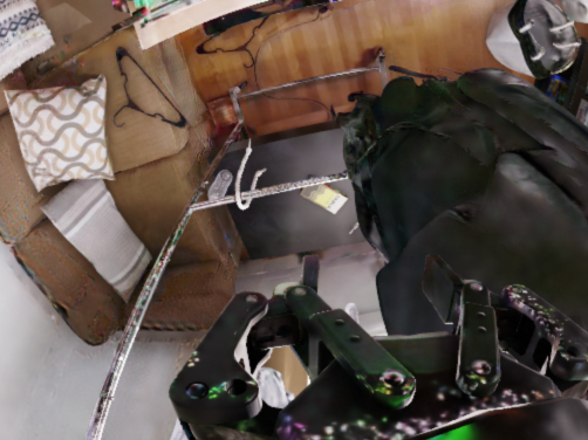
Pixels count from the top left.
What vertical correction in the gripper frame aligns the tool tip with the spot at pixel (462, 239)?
You'd move 2.3 inches down.
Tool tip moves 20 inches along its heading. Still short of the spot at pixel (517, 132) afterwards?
no
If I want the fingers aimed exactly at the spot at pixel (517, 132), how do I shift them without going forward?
Adjust 10.6 inches right and 3.5 inches up.
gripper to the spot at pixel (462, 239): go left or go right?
Right, as far as I can tell.
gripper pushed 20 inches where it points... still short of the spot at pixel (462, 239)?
no
